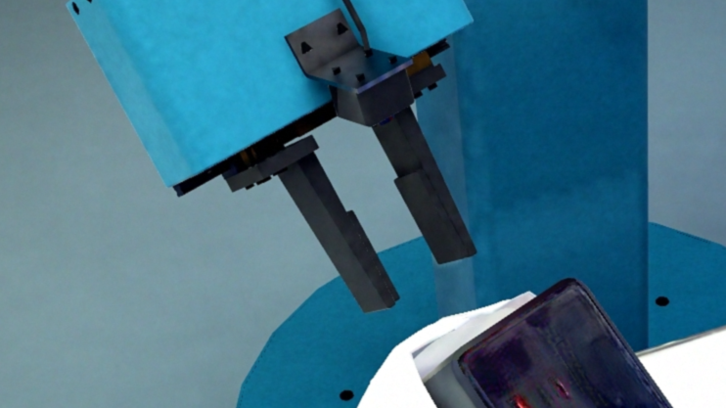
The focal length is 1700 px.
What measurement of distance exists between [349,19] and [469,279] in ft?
2.085

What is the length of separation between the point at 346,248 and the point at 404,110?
2.47 inches

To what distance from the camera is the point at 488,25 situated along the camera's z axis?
3.695 feet

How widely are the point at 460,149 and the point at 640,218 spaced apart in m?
0.163

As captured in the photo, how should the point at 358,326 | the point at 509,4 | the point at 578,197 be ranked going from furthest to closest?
1. the point at 358,326
2. the point at 578,197
3. the point at 509,4

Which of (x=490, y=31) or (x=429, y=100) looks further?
(x=429, y=100)

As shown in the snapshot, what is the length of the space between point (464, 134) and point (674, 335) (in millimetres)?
442

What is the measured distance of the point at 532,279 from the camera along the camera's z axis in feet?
4.183

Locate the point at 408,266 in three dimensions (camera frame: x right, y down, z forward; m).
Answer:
(0.044, 0.061, 1.650)

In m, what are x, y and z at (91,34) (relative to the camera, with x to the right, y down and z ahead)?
(-0.106, -0.066, 0.661)

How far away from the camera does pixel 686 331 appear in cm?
154.0

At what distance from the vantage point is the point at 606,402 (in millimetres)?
646

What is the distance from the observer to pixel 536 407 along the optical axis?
636 mm

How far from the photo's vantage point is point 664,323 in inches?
61.04

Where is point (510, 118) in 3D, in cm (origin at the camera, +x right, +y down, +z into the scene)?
(10.2, -5.9, 117.8)

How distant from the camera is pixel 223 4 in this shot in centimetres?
65.3

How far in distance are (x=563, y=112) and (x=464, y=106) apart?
73 millimetres

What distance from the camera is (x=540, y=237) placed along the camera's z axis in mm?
1252

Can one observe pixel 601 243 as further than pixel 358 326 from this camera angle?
No

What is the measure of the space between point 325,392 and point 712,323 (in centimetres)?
35.9

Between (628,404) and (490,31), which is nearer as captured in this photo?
(628,404)

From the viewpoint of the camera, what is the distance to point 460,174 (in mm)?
1226

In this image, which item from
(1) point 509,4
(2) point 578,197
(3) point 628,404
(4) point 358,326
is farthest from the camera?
(4) point 358,326
